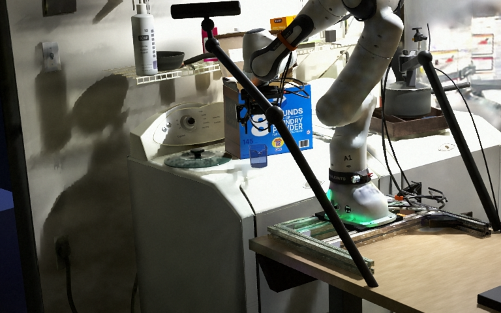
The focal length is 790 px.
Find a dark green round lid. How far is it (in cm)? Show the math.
Position in the image: (218, 158)
Opposite edges: (163, 160), (232, 155)
Apparent span = √((232 − 163)² + (160 − 155)²) = 69 px
Actual span ≈ 24.4 cm
Distance from the camera = focal length × actual span / apparent span = 790 × 24.4 / 69 = 279.4 cm
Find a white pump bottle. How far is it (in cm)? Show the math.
Position in the image: (141, 45)
Opposite edges: (133, 38), (155, 37)
Apparent span = √((155 − 133)² + (38 − 37)²) = 22 px
Actual span ≈ 7.9 cm
Distance from the camera = focal length × actual span / apparent span = 790 × 7.9 / 22 = 283.7 cm
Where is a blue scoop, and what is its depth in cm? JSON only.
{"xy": [258, 150], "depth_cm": 273.9}
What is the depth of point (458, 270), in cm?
206.3
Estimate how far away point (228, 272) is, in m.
2.581
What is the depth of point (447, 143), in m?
3.097
